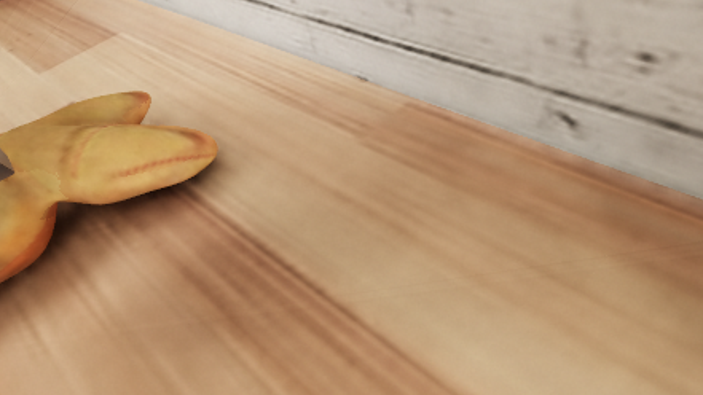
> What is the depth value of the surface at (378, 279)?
84 mm
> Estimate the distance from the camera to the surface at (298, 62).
142 mm
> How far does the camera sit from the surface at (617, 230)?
81 mm
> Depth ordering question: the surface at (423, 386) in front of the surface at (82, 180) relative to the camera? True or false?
true
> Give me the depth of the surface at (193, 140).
109 mm
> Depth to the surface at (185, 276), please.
93 mm
